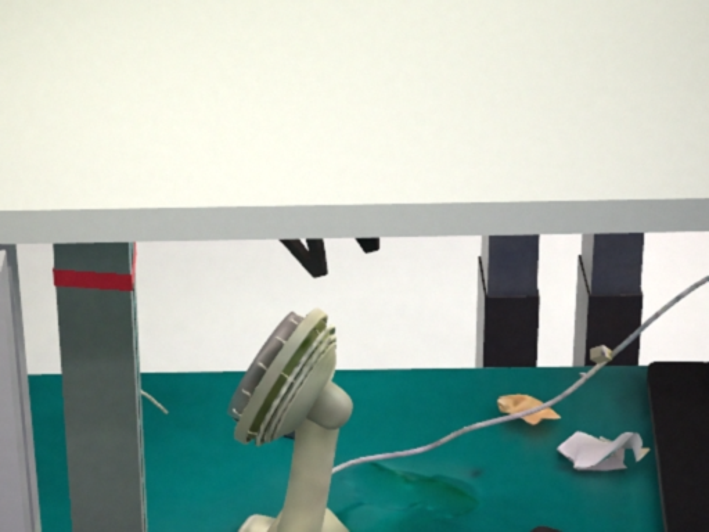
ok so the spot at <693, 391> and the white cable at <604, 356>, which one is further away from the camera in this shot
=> spot at <693, 391>
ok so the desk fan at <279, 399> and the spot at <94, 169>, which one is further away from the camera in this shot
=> desk fan at <279, 399>
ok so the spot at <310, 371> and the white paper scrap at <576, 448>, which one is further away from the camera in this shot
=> white paper scrap at <576, 448>
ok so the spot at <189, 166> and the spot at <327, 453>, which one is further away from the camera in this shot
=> spot at <327, 453>
